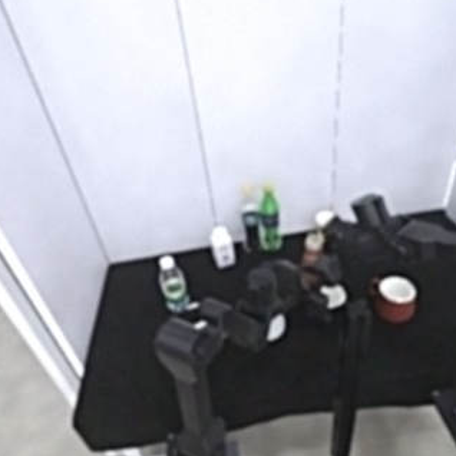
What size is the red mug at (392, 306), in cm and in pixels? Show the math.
True span ≈ 11.5 cm
Opposite edges: (392, 278), (392, 322)
Span in the image = 322 − 278 = 44 px
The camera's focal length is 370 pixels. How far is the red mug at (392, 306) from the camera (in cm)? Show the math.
Depth = focal length × true span / span in the image = 370 × 11.5 / 44 = 96.7 cm
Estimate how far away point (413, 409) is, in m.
1.516
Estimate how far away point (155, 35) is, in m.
0.935
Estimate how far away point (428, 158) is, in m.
1.220
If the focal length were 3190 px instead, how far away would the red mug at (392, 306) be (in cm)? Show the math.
Depth = focal length × true span / span in the image = 3190 × 11.5 / 44 = 833.8 cm
